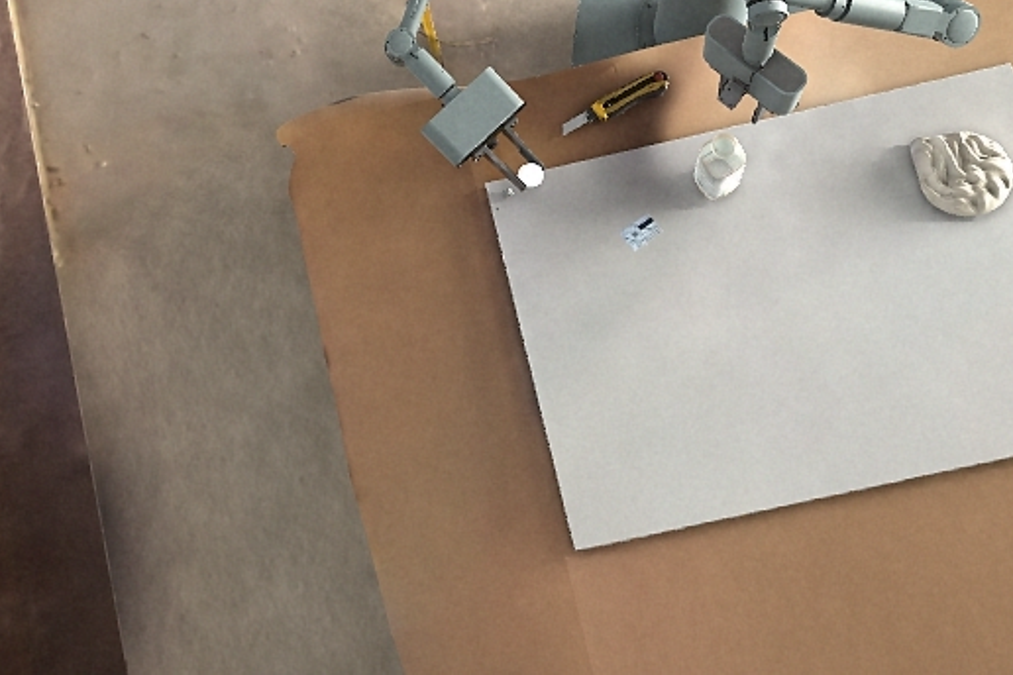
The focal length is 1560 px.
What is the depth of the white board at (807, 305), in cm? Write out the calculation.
Real span ~ 61.9 cm
Edges: (765, 119), (850, 492)
Apparent span = sqrt((850 - 765)**2 + (492 - 119)**2) = 383 px
Depth = focal length * real span / apparent span = 1560 * 61.9 / 383 = 252.1 cm
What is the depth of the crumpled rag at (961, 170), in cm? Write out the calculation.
Real span ~ 13.5 cm
Edges: (961, 131), (961, 215)
Apparent span = 215 - 131 = 84 px
Depth = focal length * real span / apparent span = 1560 * 13.5 / 84 = 250.7 cm
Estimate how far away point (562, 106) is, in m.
2.718
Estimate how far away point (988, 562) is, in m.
2.356
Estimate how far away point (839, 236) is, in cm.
255.1
